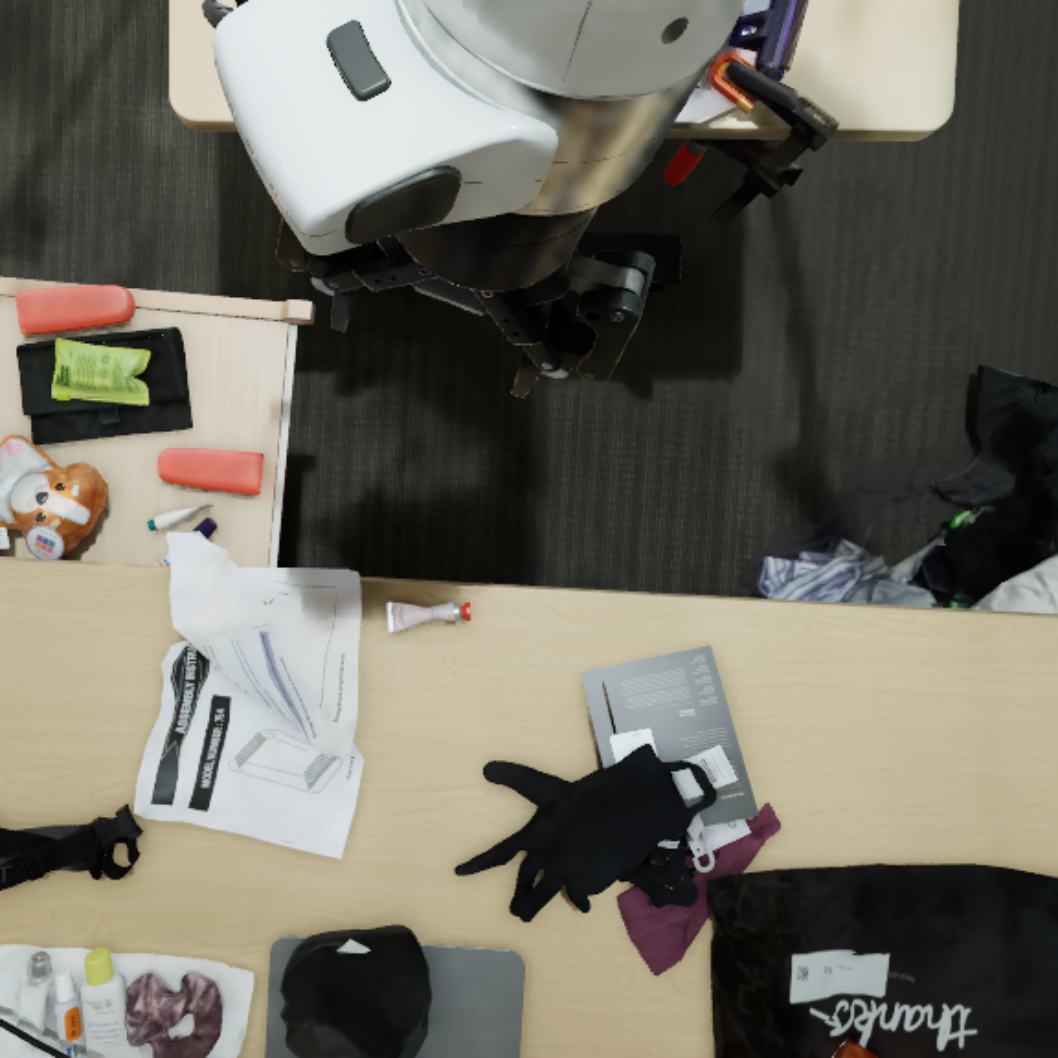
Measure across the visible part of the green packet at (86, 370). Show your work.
Physical size ~ 8.5 cm
Opposite edges: (55, 368), (139, 374)
Size in the image = sqrt((139 - 55)**2 + (374 - 368)**2) = 84 px
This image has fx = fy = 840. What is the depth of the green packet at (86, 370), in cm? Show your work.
Distance from the camera = focal length * physical size / size in the image = 840 * 8.5 / 84 = 85.0 cm
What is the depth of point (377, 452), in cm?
156.1
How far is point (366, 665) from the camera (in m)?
0.81
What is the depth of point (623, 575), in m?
1.56
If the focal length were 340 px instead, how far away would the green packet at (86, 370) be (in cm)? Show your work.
Distance from the camera = focal length * physical size / size in the image = 340 * 8.5 / 84 = 34.4 cm
